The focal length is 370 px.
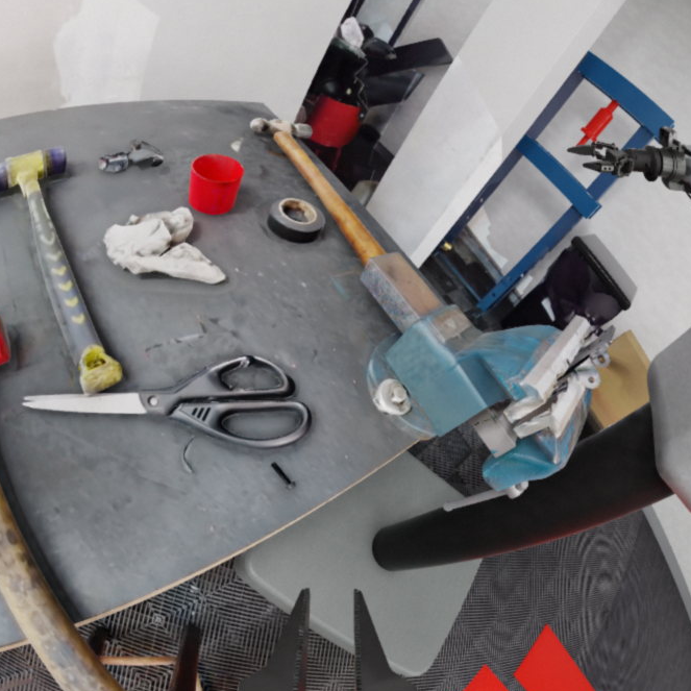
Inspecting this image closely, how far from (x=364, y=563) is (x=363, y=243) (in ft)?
2.579

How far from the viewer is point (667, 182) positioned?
51.9cm

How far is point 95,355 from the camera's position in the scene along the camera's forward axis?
206mm

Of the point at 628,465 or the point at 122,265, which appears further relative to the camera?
the point at 628,465

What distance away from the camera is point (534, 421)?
20.6 cm

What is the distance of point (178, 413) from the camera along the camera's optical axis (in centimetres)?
22.0

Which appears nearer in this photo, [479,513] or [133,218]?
[133,218]

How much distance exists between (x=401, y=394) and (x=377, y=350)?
49mm

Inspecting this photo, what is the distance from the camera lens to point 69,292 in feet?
0.685

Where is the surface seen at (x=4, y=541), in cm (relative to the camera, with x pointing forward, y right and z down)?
(11.6, -17.8, 10.6)

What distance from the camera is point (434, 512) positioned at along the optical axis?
2.331 feet

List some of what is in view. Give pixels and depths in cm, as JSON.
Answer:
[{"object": "scissors", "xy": [174, 409], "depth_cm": 22.0}, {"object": "blue bench vise", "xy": [437, 390], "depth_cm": 28.5}, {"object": "ball peen hammer", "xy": [350, 227], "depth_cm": 40.0}, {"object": "white crumpled rag", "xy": [145, 240], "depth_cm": 26.3}, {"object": "wooden stool", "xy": [187, 681], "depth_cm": 42.6}]

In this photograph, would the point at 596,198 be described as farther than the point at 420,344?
Yes

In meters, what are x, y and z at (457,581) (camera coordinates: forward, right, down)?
(0.872, 0.312, 0.668)

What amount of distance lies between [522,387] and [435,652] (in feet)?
3.107

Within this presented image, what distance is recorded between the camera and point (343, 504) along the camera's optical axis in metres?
0.896

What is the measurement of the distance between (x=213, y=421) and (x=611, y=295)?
1.863 meters

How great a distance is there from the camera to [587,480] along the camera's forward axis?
390 mm
